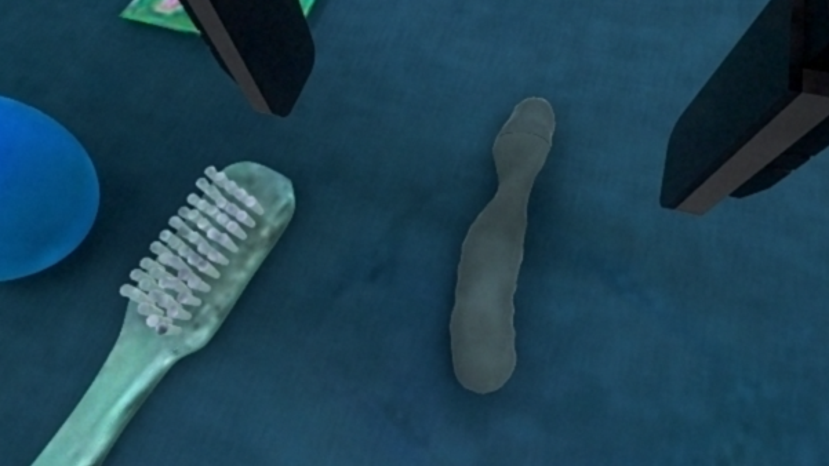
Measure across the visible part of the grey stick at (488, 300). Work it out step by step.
True span ≈ 9.0 cm
Opposite edges: (474, 391), (516, 132)
Apparent span = √((516 − 474)² + (391 − 132)²) = 262 px
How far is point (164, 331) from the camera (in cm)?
14.5
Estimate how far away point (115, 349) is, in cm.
15.4
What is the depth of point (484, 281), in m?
0.14
